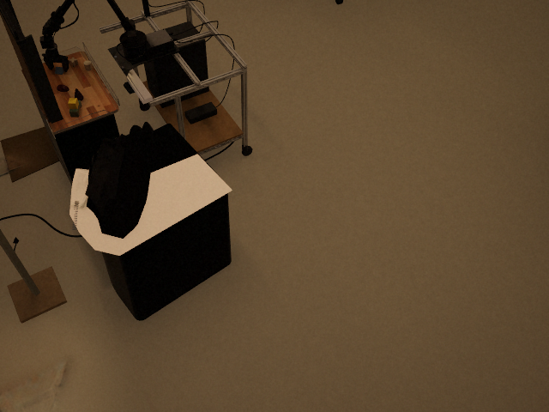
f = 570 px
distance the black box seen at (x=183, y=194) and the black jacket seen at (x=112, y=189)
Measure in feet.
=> The distance is about 0.8 feet.
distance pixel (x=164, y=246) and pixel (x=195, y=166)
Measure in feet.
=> The distance is about 1.0 feet.
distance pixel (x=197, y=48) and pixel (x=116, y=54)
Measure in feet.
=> The distance is about 1.3 feet.
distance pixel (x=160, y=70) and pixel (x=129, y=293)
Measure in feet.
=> The distance is about 3.3 feet.
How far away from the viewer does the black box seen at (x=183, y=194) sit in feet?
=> Roughly 6.4 feet.
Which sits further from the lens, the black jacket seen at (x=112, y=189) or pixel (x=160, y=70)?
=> Pixel (x=160, y=70) is deeper.
